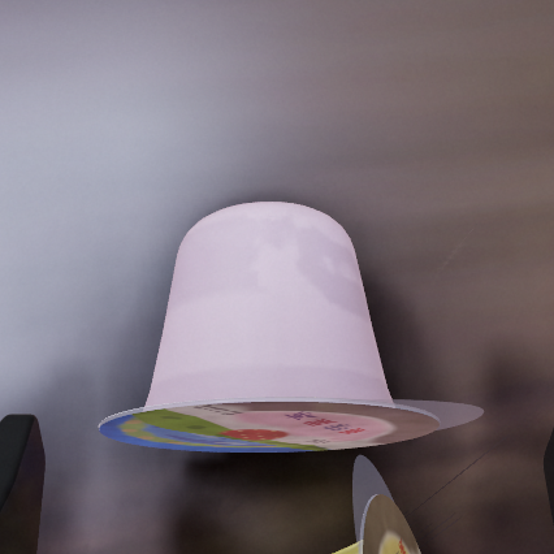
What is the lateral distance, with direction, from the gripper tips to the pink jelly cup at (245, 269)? left 7 millimeters
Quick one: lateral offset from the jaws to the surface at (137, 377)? left 25 millimeters
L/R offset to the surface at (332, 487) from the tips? right 9 millimeters
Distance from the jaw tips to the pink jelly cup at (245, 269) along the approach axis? around 13 millimeters
